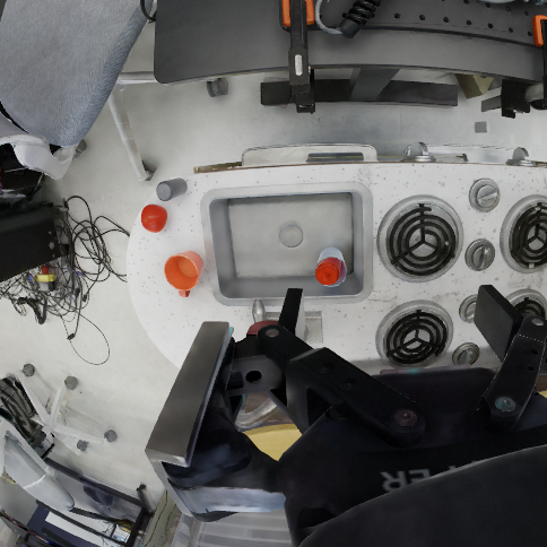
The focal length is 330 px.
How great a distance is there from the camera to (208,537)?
300mm

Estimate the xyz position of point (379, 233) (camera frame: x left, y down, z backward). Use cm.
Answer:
(-14.9, -5.6, -45.1)

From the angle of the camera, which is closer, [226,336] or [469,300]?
[226,336]

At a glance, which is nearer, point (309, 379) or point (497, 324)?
point (309, 379)

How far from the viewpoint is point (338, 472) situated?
0.06m

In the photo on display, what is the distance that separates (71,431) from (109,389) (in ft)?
1.34

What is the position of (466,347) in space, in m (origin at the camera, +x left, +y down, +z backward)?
(-0.327, 0.136, -0.500)

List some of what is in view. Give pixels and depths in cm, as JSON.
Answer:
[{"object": "chair", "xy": [55, 44], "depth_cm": 48.5}, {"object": "orange cup", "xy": [190, 270], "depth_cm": 52.3}]

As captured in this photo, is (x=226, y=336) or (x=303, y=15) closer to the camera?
(x=226, y=336)

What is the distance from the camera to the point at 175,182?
443 millimetres

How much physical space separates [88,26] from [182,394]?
73.0 centimetres

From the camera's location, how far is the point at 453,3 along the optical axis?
0.21 metres

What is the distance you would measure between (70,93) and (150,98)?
0.49m

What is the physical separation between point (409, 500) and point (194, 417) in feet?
0.17

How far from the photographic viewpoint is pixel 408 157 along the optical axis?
449mm

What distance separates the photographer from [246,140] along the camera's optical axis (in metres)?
0.97

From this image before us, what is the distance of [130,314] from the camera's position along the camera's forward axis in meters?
1.27

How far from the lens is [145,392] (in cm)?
143.1
